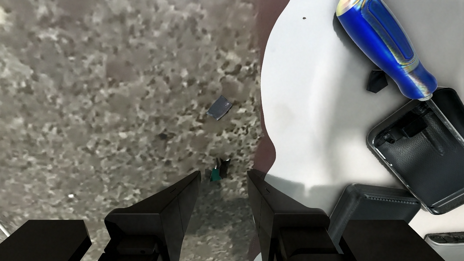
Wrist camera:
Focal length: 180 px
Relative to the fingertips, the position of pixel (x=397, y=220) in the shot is lower.
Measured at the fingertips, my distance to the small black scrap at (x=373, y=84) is 5.6 inches.
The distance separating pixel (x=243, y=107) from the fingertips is 2.5 inches.
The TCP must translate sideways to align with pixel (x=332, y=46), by 3.2 inches right.
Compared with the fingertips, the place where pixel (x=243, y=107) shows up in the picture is higher.
